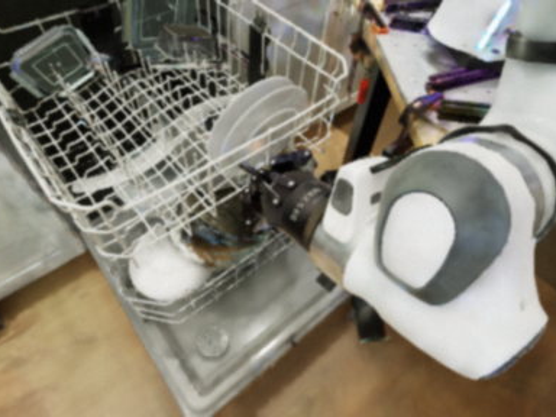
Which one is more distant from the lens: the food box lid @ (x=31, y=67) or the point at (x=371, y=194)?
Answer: the food box lid @ (x=31, y=67)
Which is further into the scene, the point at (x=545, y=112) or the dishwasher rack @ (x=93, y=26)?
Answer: the dishwasher rack @ (x=93, y=26)
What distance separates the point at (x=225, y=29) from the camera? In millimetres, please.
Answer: about 912mm
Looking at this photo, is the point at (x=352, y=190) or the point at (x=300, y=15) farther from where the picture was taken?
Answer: the point at (x=300, y=15)
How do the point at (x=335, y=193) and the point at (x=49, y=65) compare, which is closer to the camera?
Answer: the point at (x=335, y=193)
